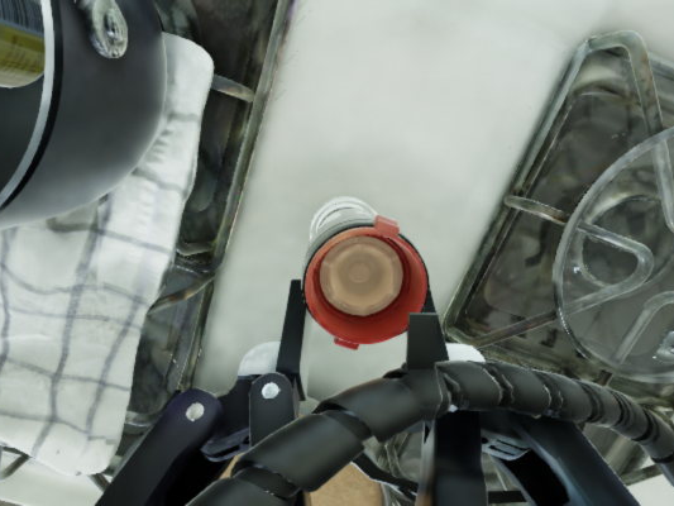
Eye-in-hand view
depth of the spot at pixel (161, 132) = 0.19 m
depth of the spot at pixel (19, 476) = 0.32 m
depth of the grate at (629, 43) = 0.18 m
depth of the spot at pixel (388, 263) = 0.12 m
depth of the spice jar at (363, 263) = 0.13 m
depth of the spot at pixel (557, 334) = 0.29 m
